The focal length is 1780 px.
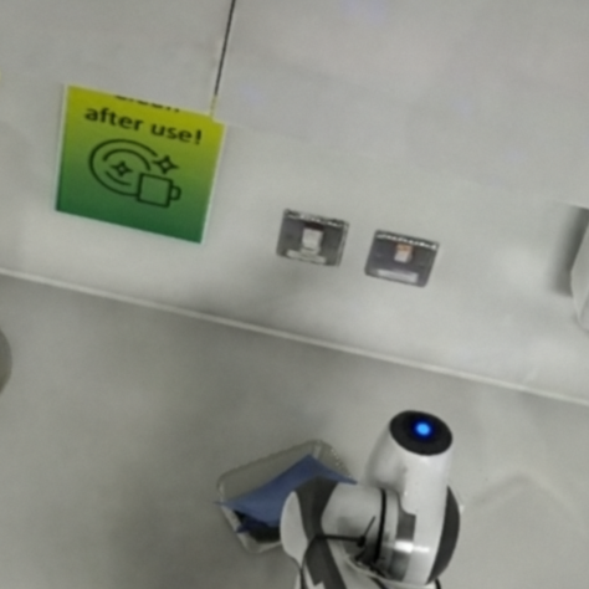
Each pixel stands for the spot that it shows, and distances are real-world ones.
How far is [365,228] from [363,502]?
0.590 meters

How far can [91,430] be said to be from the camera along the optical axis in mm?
2363

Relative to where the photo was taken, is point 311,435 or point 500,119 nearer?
point 500,119

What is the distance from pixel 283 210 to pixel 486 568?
0.540 metres

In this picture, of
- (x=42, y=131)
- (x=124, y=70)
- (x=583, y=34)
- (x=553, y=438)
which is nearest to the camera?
(x=583, y=34)

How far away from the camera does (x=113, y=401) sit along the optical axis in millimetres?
2399

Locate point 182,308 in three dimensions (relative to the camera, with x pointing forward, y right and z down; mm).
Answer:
(2519, -159, 20)

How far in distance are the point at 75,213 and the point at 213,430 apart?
1.135 feet

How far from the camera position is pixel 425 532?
1836mm

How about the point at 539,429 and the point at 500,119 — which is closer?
the point at 500,119

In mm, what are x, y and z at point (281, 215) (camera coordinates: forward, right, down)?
(2353, -17, -104)

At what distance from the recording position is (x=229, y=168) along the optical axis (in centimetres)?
230.2

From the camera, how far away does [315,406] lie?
2.453m

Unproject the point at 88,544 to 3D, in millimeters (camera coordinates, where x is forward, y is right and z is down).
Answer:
(2248, -259, 315)

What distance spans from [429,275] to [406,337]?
139mm

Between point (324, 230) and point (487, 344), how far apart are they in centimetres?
30.8

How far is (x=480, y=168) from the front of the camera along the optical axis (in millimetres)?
1853

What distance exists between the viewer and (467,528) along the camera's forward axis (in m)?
2.365

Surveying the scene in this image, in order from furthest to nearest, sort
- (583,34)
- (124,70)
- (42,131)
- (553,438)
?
(553,438)
(42,131)
(124,70)
(583,34)

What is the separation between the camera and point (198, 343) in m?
2.490

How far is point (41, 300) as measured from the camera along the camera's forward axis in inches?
98.10

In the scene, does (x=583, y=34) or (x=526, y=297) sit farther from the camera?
(x=526, y=297)

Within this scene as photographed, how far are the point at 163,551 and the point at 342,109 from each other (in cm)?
71.0
